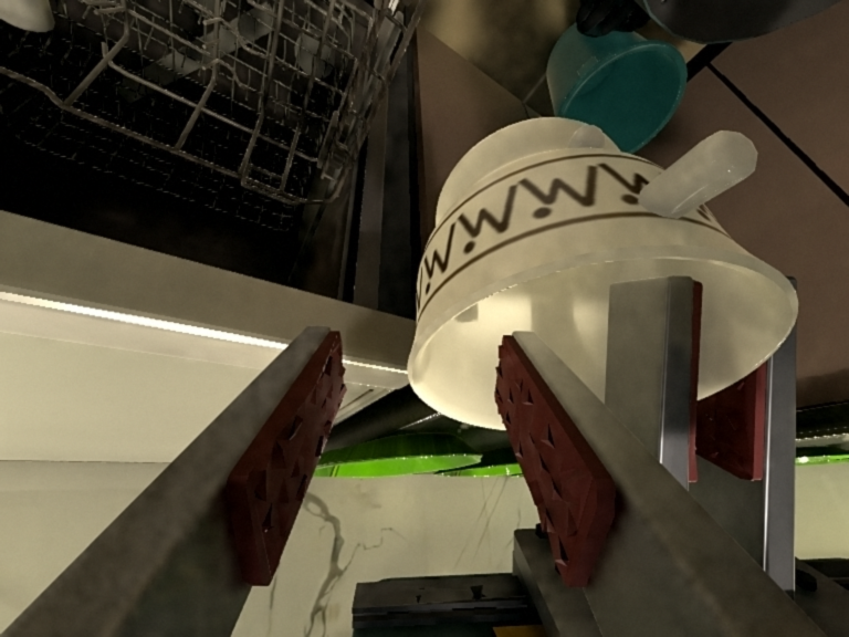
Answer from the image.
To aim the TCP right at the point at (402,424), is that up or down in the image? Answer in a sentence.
Camera frame says down.
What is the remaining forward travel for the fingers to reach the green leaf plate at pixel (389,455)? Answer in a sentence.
The green leaf plate at pixel (389,455) is 14.6 cm ahead.
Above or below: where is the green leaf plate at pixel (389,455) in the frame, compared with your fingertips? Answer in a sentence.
The green leaf plate at pixel (389,455) appears below the fingertips in the frame.
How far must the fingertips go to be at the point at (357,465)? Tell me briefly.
About 41.3 cm straight-line.
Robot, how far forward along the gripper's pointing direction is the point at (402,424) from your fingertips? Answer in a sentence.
I'd say 16.2 cm.
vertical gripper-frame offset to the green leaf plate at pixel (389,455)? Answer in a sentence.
Move 16.4 cm down.
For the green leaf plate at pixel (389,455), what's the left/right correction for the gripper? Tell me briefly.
2.6 cm to the left, more or less.
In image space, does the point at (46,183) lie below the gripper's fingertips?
No.
